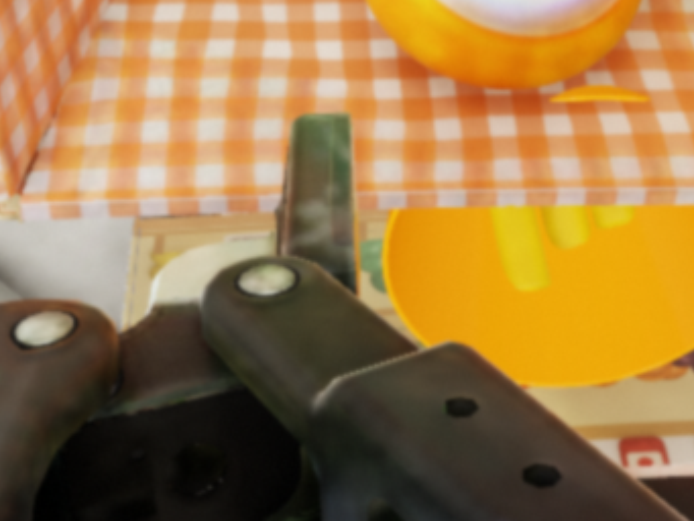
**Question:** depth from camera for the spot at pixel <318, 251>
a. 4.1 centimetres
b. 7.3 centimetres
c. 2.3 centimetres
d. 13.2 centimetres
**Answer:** d. 13.2 centimetres

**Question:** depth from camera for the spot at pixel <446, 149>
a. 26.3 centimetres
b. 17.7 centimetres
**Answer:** a. 26.3 centimetres

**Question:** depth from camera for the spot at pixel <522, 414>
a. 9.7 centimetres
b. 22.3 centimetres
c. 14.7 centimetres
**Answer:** a. 9.7 centimetres

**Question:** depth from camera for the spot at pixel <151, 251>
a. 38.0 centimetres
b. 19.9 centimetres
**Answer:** a. 38.0 centimetres

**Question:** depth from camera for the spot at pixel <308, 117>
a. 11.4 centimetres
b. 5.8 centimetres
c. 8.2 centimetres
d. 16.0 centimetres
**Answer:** d. 16.0 centimetres

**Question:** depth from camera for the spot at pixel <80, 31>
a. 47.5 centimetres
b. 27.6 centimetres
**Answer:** b. 27.6 centimetres

